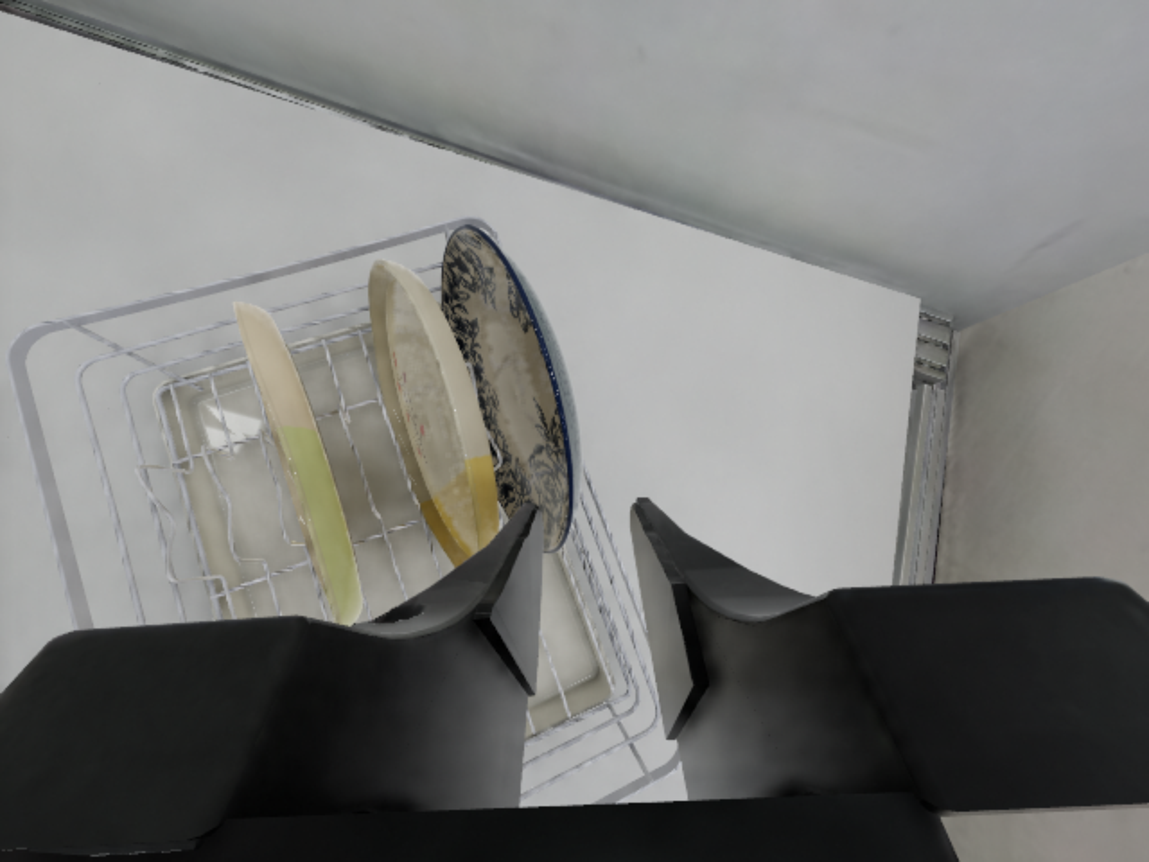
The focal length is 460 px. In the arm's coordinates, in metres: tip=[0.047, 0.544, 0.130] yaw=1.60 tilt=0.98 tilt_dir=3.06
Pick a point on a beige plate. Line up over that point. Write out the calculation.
Beige plate: at (311, 498)
Spot straight below the gripper: (540, 501)
Error right in the image ≈ -0.113 m
Error up in the image ≈ 0.007 m
Image right, in the arm's axes = (cos(yaw), sin(yaw)) = (cos(1.60), sin(1.60)) = (-0.029, 1.000)
Image up, in the arm's axes = (-sin(yaw), cos(yaw)) = (-1.000, -0.029)
Move = error right × image right + error up × image up = -0.113 × (-0.029, 1.000) + 0.007 × (-1.000, -0.029) = (-0.004, -0.113) m
Target = tip + move = (0.047, 0.544) + (-0.004, -0.113) = (0.043, 0.431) m
Length of the move = √((-0.004)² + (-0.113)²) = 0.113 m
Lined up already (within 0.02 m)? 0.113 ≥ 0.02, so no
